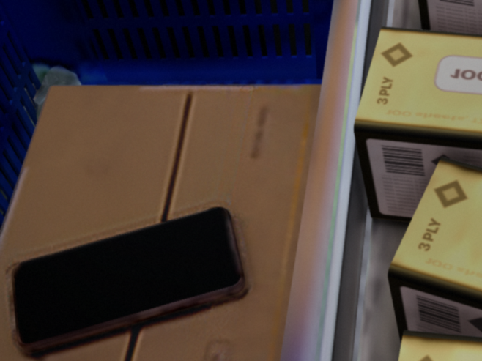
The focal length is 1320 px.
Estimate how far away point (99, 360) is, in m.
0.925
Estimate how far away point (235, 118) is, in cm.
106.0
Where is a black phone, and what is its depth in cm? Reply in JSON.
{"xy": [115, 263], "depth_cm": 96.7}
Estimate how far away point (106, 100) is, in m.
1.089
